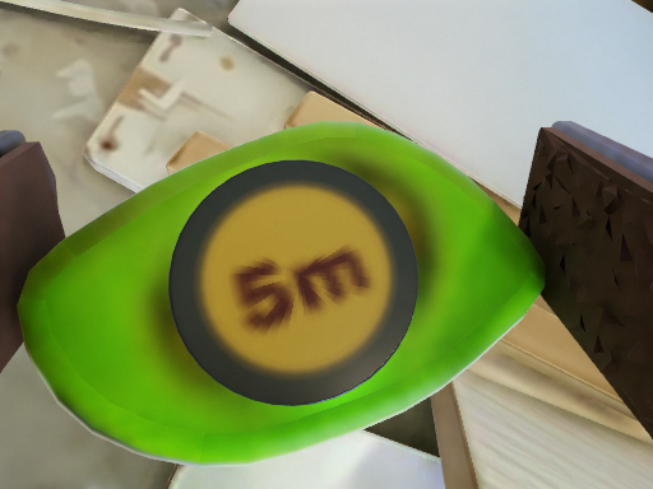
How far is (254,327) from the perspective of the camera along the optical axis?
68mm

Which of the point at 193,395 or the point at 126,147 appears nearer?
the point at 193,395

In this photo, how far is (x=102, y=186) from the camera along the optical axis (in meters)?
0.208

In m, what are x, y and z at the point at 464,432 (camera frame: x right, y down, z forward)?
(0.044, 0.060, 0.161)

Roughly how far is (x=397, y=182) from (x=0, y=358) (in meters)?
0.060

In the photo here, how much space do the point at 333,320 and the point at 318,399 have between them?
11 mm

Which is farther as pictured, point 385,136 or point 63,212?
point 63,212

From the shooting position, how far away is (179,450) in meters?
0.064

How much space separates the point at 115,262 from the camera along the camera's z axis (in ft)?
0.220

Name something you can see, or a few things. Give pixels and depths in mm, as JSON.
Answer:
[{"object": "long thin strip", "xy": [129, 22], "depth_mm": 211}, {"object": "tape measure", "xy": [268, 288], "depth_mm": 69}]

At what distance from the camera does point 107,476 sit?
0.608 feet

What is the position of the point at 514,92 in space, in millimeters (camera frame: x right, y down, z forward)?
(74, -60, 199)

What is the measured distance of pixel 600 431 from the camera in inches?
7.87

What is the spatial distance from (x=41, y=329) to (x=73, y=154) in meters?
0.167

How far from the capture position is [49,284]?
65 millimetres

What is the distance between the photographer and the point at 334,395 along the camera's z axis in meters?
0.067

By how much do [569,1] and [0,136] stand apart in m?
0.210
